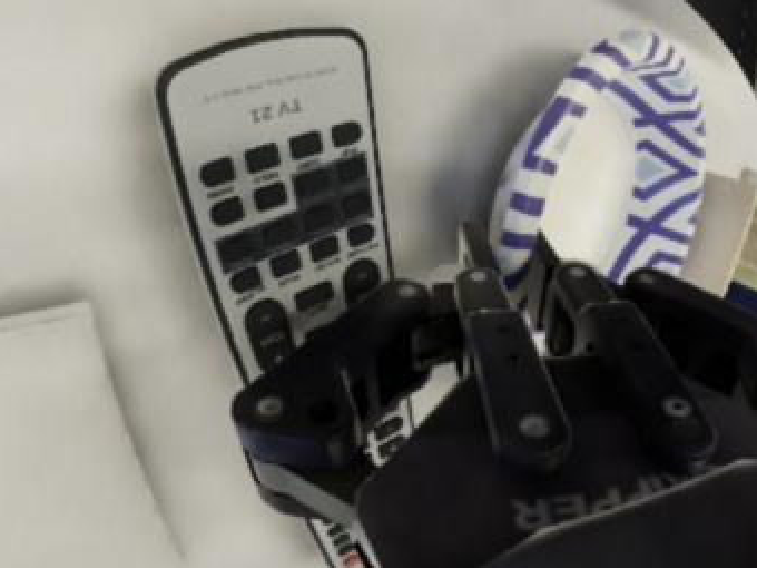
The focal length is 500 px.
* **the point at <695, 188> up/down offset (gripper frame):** 0.4 centimeters up
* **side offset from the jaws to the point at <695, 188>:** 11.1 centimeters to the right
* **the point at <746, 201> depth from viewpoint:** 21.7 centimeters
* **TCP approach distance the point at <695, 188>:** 4.8 centimeters
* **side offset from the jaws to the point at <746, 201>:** 14.3 centimeters to the right
